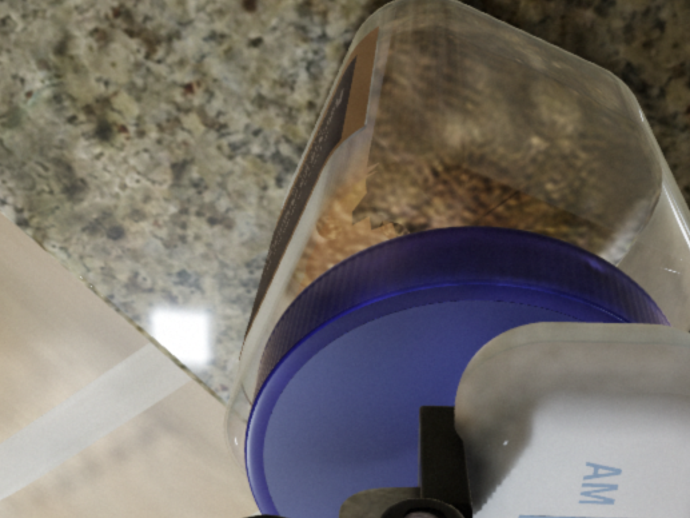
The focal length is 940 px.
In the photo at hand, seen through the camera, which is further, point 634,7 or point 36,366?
point 36,366

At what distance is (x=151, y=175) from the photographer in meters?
0.39

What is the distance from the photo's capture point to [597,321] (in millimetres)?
204

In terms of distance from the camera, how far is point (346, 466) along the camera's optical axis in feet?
0.76

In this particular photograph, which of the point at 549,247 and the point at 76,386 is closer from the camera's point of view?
the point at 549,247

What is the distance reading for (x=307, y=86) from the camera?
365mm

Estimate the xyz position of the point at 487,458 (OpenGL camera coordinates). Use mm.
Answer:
(22, -31, -146)

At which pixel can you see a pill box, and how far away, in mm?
(545,442), 141 mm

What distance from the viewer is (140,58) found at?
364 millimetres

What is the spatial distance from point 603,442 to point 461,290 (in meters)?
0.07

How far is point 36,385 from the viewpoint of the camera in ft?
1.88

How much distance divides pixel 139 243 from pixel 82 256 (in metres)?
0.03

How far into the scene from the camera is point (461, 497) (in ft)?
0.43

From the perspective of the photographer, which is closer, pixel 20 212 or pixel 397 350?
pixel 397 350

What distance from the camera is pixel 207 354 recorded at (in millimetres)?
437

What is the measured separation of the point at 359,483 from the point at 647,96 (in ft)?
0.66

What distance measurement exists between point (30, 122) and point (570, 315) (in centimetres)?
25.9

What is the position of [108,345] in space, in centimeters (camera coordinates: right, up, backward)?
(-13.8, -5.0, -55.2)
